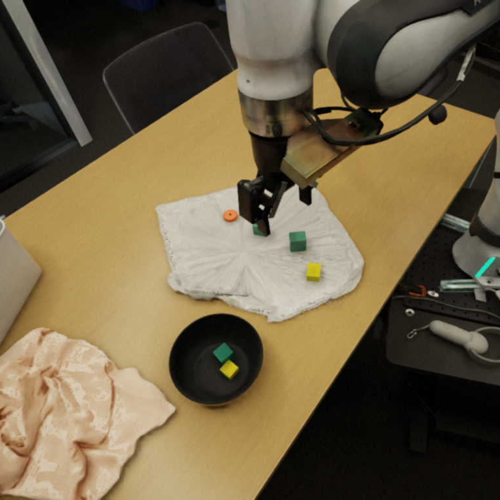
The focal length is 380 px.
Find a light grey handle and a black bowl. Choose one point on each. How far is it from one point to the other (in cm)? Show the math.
Light grey handle: pixel (470, 342), depth ≈ 82.0 cm
Black bowl: pixel (243, 340), depth ≈ 75.2 cm
Gap in the image plane ≈ 48.2 cm
Depth gap = 82.0 - 75.2 = 6.8 cm
Distance = sqrt(gap in the image plane^2 + depth gap^2) = sqrt(48.2^2 + 6.8^2) = 48.7 cm
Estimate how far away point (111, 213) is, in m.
0.997
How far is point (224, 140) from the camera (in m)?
1.172
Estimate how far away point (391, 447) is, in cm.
155.0
